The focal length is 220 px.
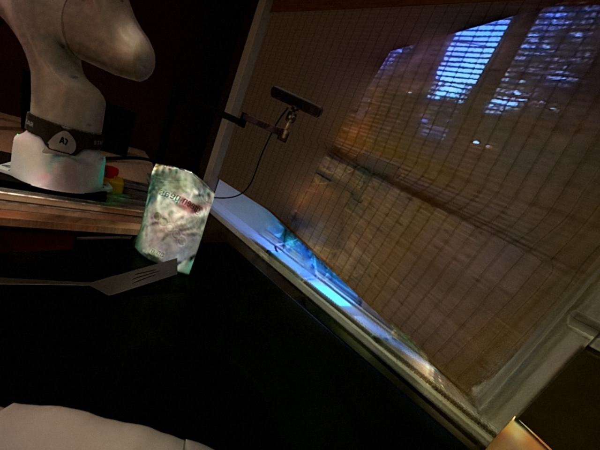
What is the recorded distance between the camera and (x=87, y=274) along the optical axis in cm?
36.1

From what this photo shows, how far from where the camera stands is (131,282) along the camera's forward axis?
362 mm

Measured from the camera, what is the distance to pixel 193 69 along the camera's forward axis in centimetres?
142.6

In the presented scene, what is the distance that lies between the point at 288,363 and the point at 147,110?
65.17 inches

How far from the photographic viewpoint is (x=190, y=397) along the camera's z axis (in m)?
0.261

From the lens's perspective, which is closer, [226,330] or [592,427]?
[226,330]

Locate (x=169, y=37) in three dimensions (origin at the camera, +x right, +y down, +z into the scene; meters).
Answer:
(-0.766, -1.102, 1.264)

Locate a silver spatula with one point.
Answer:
(113,282)

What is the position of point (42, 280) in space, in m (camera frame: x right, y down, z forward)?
(-0.379, 0.081, 0.316)

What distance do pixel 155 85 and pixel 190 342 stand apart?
1602 mm

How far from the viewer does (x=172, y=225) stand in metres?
0.451

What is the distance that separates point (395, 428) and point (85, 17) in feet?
2.912

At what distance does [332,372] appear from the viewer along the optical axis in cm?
38.3

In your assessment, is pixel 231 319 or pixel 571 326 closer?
pixel 231 319

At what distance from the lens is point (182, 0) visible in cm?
123.2

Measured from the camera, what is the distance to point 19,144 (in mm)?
442

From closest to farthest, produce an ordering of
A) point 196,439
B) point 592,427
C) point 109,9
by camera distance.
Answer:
1. point 196,439
2. point 109,9
3. point 592,427

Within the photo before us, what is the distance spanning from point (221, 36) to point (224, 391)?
194.5cm
